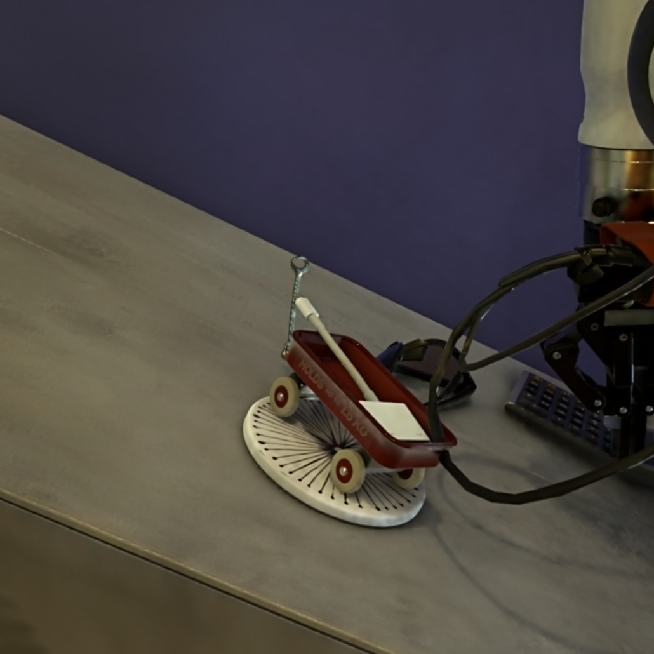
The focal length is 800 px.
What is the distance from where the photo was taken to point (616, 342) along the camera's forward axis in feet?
1.735

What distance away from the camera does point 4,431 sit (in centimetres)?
33.2

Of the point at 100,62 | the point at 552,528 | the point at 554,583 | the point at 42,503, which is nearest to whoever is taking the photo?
the point at 42,503

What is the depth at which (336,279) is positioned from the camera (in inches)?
28.06

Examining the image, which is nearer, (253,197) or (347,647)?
(347,647)

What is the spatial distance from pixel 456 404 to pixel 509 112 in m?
0.266

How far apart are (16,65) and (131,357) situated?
386 mm

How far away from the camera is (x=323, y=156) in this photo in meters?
0.702

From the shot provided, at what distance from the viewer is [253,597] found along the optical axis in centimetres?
30.7

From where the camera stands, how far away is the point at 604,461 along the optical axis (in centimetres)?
58.0

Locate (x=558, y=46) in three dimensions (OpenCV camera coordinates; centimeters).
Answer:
(19.0, -23.0, 65.8)

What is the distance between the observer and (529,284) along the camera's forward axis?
28.76 inches

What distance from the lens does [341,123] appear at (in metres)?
0.691

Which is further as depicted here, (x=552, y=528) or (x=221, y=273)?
(x=221, y=273)

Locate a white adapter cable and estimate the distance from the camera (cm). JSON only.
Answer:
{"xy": [400, 415], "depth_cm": 40.1}

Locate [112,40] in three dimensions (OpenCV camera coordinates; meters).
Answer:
(-0.177, -0.237, 0.680)

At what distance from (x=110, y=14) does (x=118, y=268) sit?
267 millimetres

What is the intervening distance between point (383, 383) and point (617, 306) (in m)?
0.142
